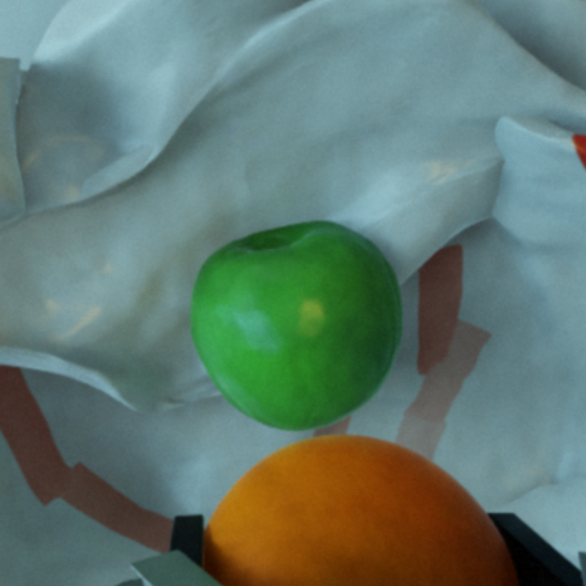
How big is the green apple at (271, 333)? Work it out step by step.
Actual span ≈ 7.3 cm
Edges: (197, 350), (402, 305)
Span in pixels = √((402 − 197)² + (350 − 305)²) = 210 px
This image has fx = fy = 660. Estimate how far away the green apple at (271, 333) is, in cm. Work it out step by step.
Distance from the camera = focal length × actual span ÷ span in pixels = 660 × 7.3 ÷ 210 = 22.9 cm
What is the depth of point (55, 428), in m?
0.291
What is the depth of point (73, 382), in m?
0.287
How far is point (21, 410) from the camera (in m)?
0.285
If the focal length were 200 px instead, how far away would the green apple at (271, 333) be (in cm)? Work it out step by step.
Distance from the camera = focal length × actual span ÷ span in pixels = 200 × 7.3 ÷ 210 = 7.0 cm
